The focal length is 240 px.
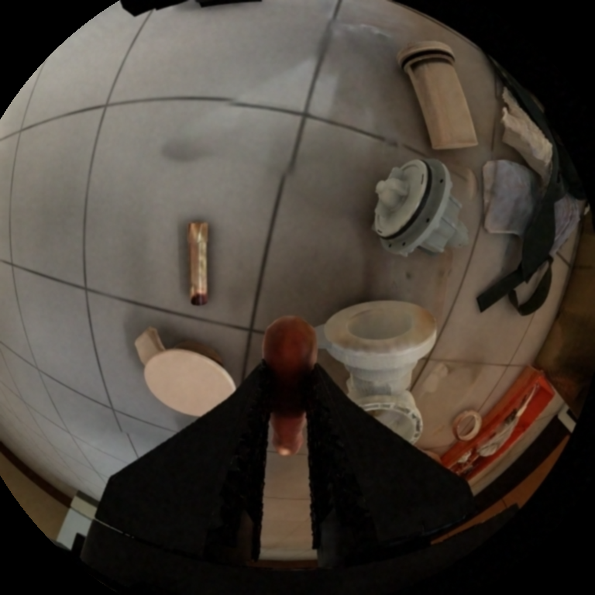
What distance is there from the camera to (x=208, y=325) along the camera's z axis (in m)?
0.220

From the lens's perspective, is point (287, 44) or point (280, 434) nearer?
point (280, 434)

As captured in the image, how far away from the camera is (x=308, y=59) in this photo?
0.134m

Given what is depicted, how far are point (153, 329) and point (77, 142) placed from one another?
22.7 cm

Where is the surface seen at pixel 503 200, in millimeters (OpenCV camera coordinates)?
(215, -102, 169)

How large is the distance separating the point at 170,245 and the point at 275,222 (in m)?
0.096

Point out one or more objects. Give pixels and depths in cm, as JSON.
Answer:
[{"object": "beige rag", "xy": [517, 141], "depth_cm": 12.5}, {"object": "grey pump motor", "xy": [407, 214], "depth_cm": 11.7}, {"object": "dark red tool handle", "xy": [294, 359], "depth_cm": 7.5}, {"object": "beige filter plug", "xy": [426, 66], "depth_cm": 10.5}, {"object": "mottled tape ring", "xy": [466, 414], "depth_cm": 29.3}]

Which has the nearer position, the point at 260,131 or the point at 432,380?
the point at 260,131

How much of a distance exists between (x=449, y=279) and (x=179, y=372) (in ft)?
0.924

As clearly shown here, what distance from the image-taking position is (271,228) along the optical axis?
0.191 meters

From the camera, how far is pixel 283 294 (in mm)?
212

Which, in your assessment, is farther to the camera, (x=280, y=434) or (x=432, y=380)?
(x=432, y=380)

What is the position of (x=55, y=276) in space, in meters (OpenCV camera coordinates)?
(-0.302, -0.026, 0.187)

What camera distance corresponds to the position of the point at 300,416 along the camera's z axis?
0.299 ft

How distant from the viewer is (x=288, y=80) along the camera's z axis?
0.143 meters

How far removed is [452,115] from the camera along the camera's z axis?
120 millimetres

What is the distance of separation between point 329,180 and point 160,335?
0.222 m

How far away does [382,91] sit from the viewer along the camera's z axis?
0.482ft
